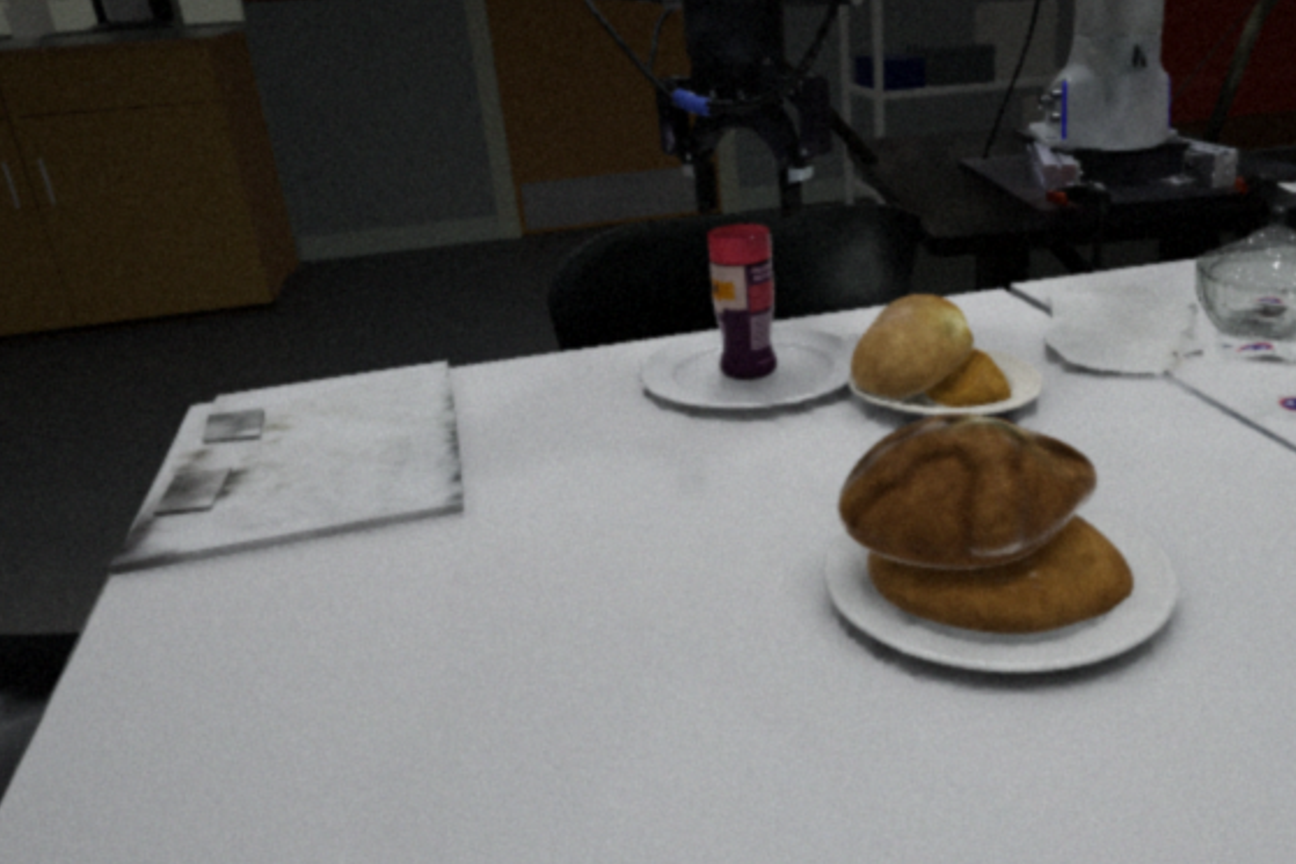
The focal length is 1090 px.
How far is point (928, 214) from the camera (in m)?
1.396
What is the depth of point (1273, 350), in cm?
89.2
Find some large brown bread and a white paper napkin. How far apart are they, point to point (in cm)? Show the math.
Large brown bread: at (1016, 482), depth ≈ 52.4 cm
White paper napkin: at (1123, 316), depth ≈ 99.7 cm
Offset in the image plane ≈ 22.6 cm
Depth offset = 99.7 - 52.4 = 47.3 cm
Straight-line distance = √(offset in the image plane² + depth offset²) = √(22.6² + 47.3²) = 52.4 cm
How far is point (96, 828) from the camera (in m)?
0.459
